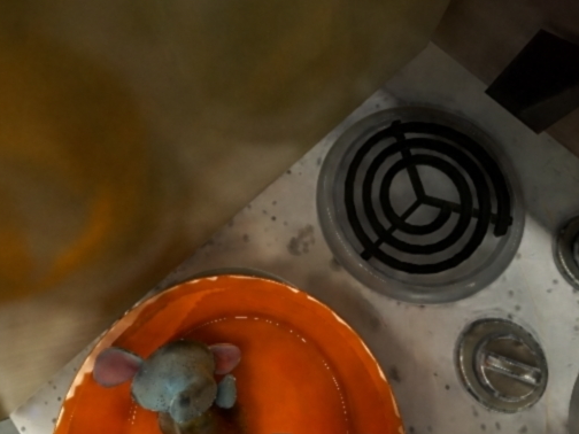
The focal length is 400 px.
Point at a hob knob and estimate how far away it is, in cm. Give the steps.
Position in the image: (494, 359)
Edge pixels: (483, 389), (528, 345)
Span in the image = sqrt((528 - 483)**2 + (389 - 345)**2) = 63 px
True span ~ 3.6 cm
Depth = focal length * true span / span in the image = 400 * 3.6 / 63 = 22.9 cm
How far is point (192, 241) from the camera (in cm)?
24.2
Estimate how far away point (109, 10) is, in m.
0.09
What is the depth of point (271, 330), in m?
0.23
